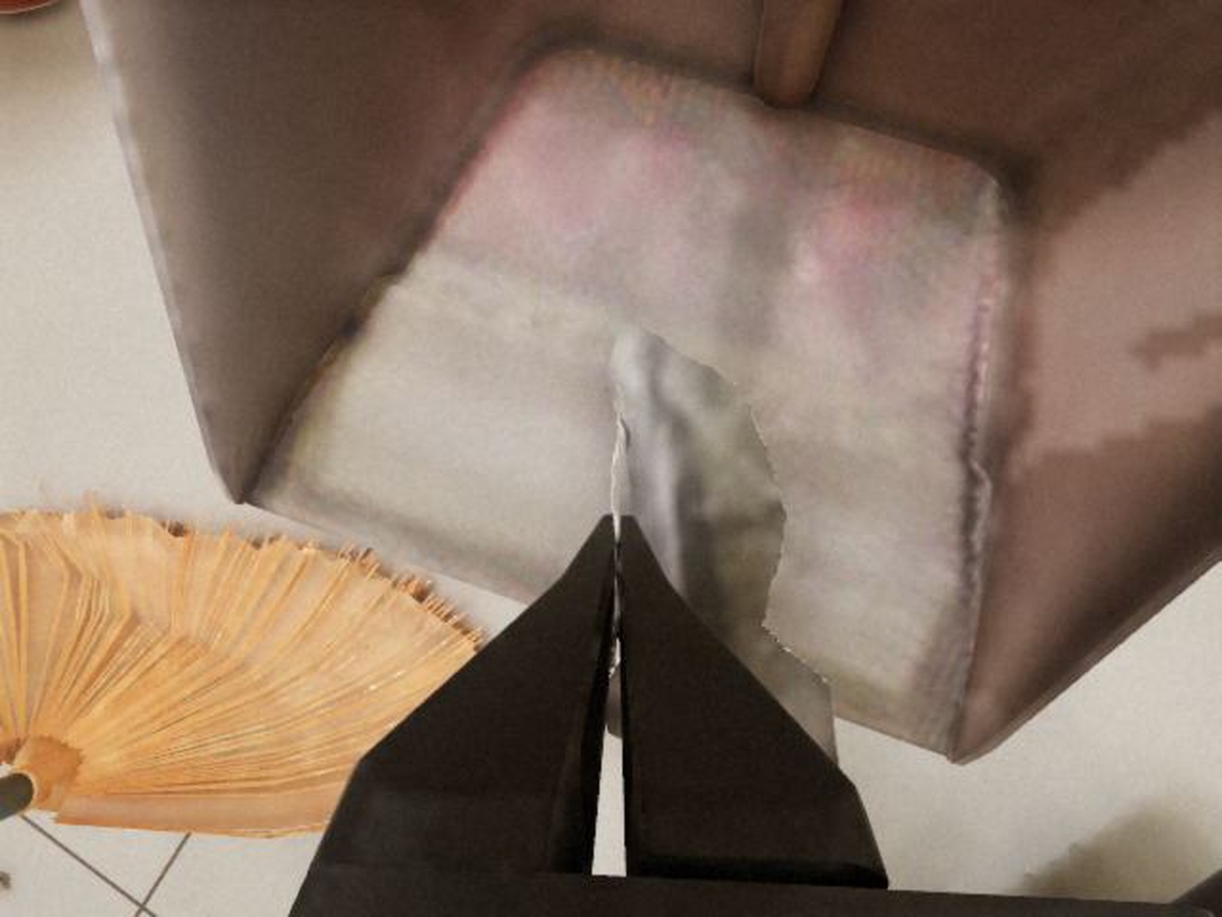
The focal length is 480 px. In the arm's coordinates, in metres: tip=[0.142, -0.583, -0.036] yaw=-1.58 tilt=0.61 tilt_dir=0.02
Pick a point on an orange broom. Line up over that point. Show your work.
Orange broom: at (119, 663)
Spot straight below the gripper: (623, 516)
Error right in the picture ≈ -0.297 m
Error up in the picture ≈ -0.104 m
Picture right, in the arm's axes = (cos(yaw), sin(yaw)) = (cos(-1.58), sin(-1.58)) = (-0.009, -1.000)
Picture up, in the arm's axes = (-sin(yaw), cos(yaw)) = (1.000, -0.009)
Move = error right · picture right + error up · picture up = -0.297 · (-0.009, -1.000) + (-0.104) · (1.000, -0.009) = (-0.101, 0.298) m
Target = tip + move = (0.142, -0.583) + (-0.101, 0.298) = (0.041, -0.285) m
Length of the move = √((-0.101)² + 0.298²) = 0.315 m
Lined up before moving (within 0.02 m)? 0.315 ≥ 0.02, so no
